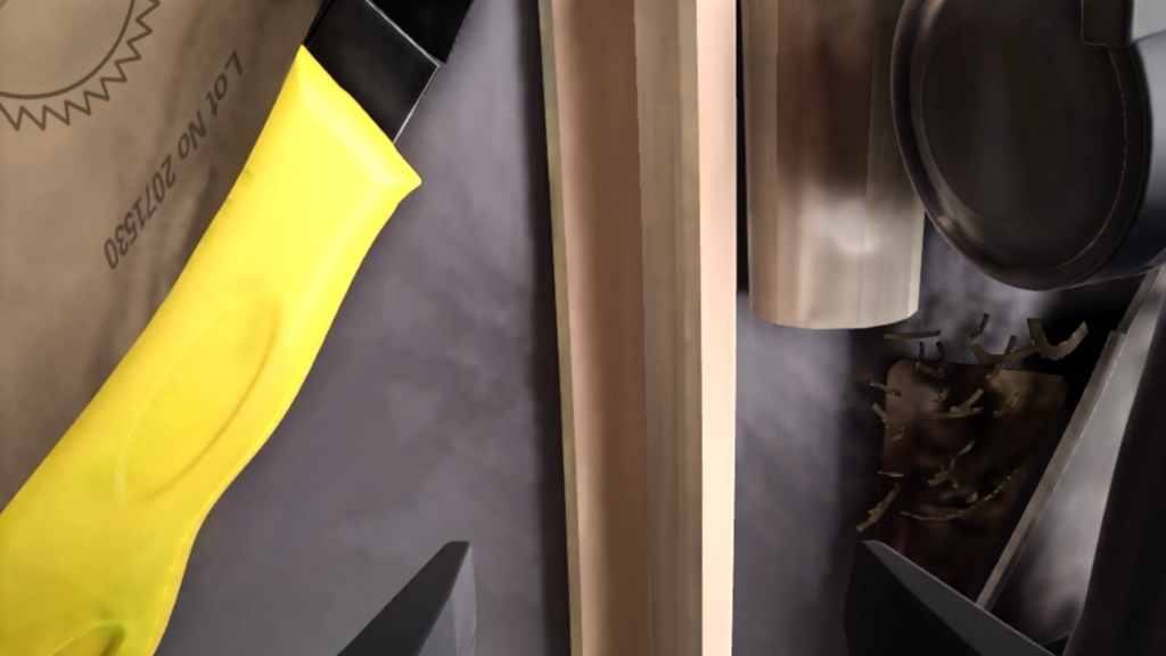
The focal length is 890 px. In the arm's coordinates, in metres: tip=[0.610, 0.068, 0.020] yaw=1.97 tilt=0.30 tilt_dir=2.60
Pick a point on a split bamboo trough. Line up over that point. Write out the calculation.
Split bamboo trough: pixel (630, 75)
Going straight down, the gripper lands at: (562, 414)
Offset right in the image ~ 0.013 m
Offset up in the image ~ 0.063 m
Image right, in the arm's axes = (cos(yaw), sin(yaw)) = (cos(1.97), sin(1.97)) = (-0.389, 0.921)
Image up, in the arm's axes = (-sin(yaw), cos(yaw)) = (-0.921, -0.389)
Move = offset right * image right + offset up * image up = 0.013 * (-0.389, 0.921) + 0.063 * (-0.921, -0.389) = (-0.063, -0.013) m
New position = tip + move = (0.610, 0.068) + (-0.063, -0.013) = (0.547, 0.055) m
Distance to move = sqrt((-0.063)**2 + (-0.013)**2) = 0.064 m
Lined up before moving (within 0.02 m)? 0.064 >= 0.02, so no
